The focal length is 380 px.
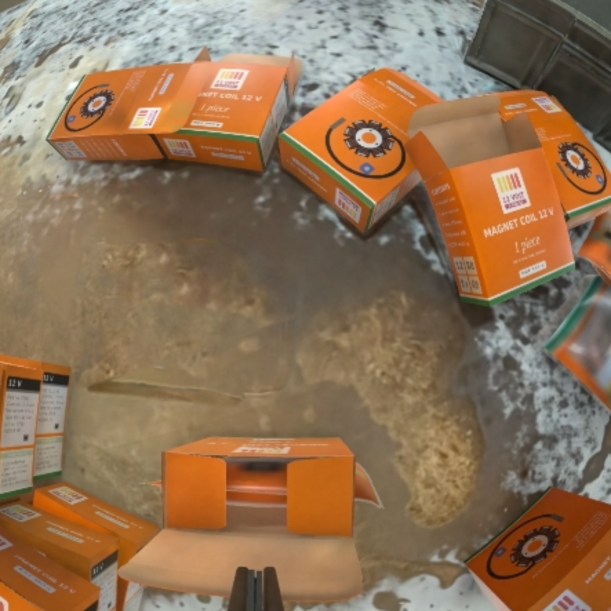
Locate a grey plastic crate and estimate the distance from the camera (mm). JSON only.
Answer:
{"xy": [535, 19], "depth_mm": 279}

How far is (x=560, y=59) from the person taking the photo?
308mm

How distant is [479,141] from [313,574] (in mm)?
345

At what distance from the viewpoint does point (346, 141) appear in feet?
0.987

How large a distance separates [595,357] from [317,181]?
0.964ft

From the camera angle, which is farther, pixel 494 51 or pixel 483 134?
pixel 494 51

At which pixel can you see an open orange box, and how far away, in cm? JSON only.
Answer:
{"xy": [243, 84], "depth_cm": 32.2}

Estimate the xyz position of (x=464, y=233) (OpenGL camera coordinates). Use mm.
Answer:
(121, 55, -268)

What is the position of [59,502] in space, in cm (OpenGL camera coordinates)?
(-19.5, -15.9, -22.9)

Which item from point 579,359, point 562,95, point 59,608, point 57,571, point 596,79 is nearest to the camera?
point 59,608

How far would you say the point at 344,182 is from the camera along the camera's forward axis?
29.0 centimetres

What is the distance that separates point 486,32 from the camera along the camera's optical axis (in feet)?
1.116

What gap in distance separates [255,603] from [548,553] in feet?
0.776

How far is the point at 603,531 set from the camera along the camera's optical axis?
167 millimetres

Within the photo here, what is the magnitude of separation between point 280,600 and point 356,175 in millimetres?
283

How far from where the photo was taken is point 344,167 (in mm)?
294

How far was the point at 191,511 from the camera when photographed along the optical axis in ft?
0.581

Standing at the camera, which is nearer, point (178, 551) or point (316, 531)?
point (178, 551)

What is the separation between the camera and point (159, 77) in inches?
12.95
